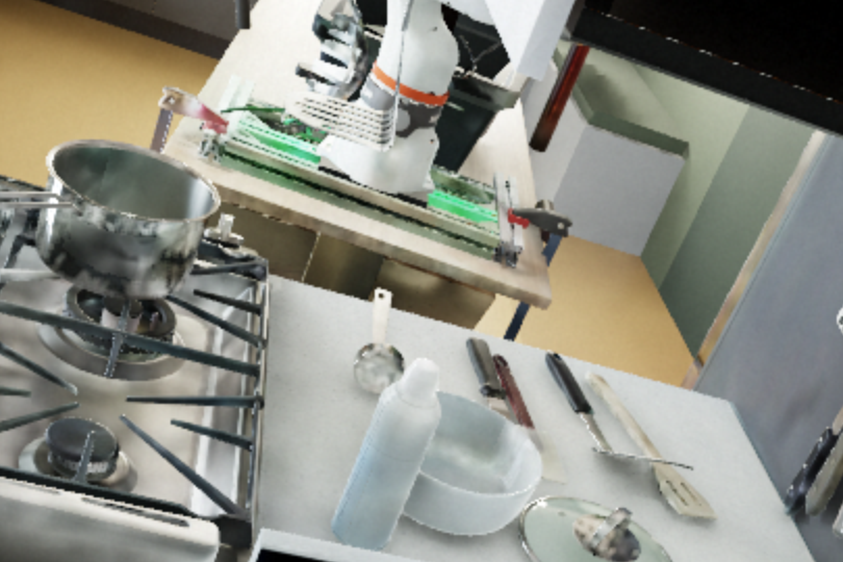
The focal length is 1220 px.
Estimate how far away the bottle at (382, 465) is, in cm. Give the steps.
Actual size ≈ 5.4 cm
Edges: (358, 456), (414, 478)
Size in the image = √((414 - 358)² + (478 - 456)²) = 60 px
Depth = focal length × actual size / size in the image = 1220 × 5.4 / 60 = 109.8 cm
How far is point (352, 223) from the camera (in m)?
1.771
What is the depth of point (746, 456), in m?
1.590
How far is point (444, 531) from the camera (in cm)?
119.3
